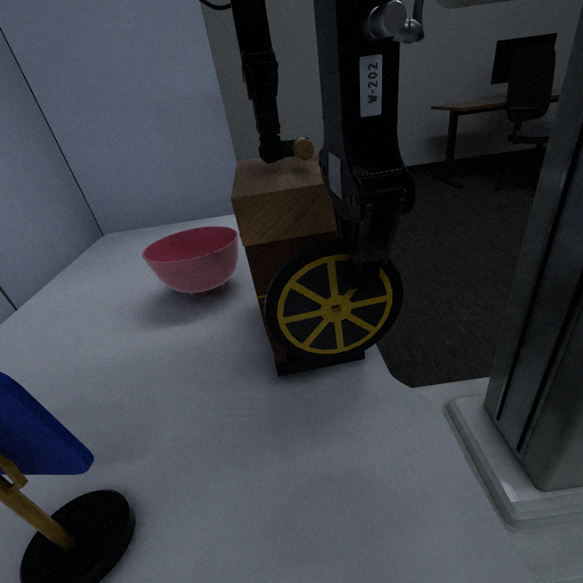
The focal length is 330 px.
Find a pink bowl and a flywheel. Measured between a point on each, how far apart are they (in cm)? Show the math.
Pink bowl: pixel (206, 269), depth ≈ 49.2 cm
Flywheel: pixel (286, 310), depth ≈ 22.0 cm
Difference across the image ≈ 16.3 cm
Depth difference = 49.2 − 22.0 = 27.2 cm
Straight-line distance = √(difference across the image² + depth difference²) = √(16.3² + 27.2²) = 31.7 cm
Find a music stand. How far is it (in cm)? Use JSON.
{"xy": [83, 528], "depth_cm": 24.3}
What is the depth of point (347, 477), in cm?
27.0
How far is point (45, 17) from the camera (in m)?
0.693
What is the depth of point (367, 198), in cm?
14.7
